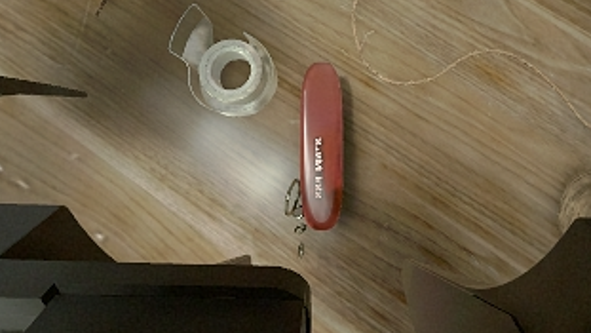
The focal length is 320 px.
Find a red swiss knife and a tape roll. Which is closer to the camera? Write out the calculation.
Red swiss knife: at (324, 202), depth ≈ 20.2 cm
Tape roll: at (187, 44), depth ≈ 24.2 cm
Comparison: 20.2 < 24.2
Closer: red swiss knife
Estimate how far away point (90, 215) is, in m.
0.229
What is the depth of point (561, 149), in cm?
23.8
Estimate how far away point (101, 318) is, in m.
0.035
